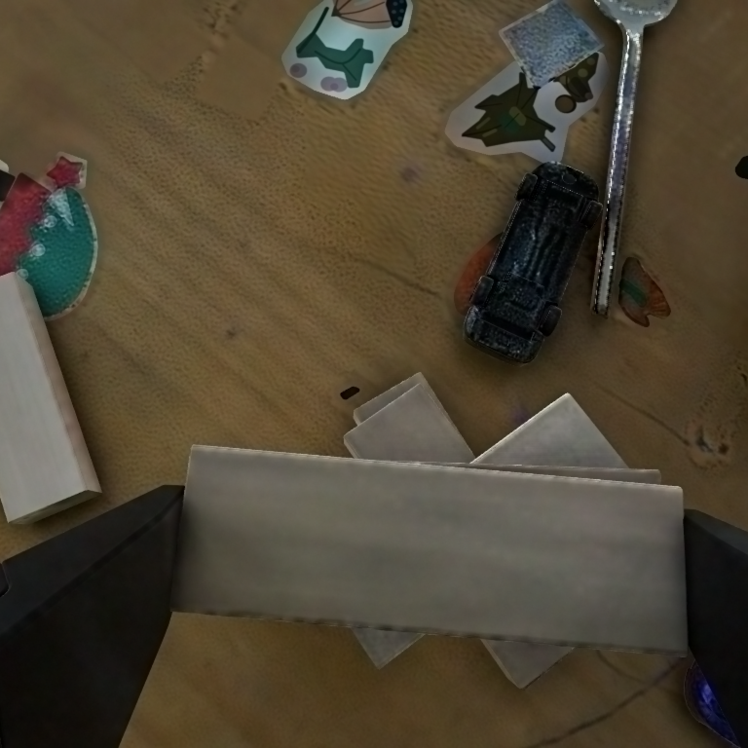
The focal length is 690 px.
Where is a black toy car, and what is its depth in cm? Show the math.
Position in the image: (522, 267)
Opposite edges: (497, 247), (569, 279)
Apparent size = sqrt((569 - 497)**2 + (279 - 247)**2) = 79 px
Actual size ~ 2.5 cm
Distance = focal length * actual size / apparent size = 690 * 2.5 / 79 = 21.8 cm
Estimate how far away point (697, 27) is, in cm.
26.3
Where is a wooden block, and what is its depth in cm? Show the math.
Position in the image: (595, 554)
Opposite edges: (179, 528), (685, 572)
Apparent size = sqrt((685 - 179)**2 + (572 - 528)**2) = 508 px
Actual size ~ 7.5 cm
Distance = focal length * actual size / apparent size = 690 * 7.5 / 508 = 10.2 cm
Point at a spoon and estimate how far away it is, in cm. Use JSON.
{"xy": [632, 24], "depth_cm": 25.5}
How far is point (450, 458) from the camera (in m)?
0.179
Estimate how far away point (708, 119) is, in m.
0.254
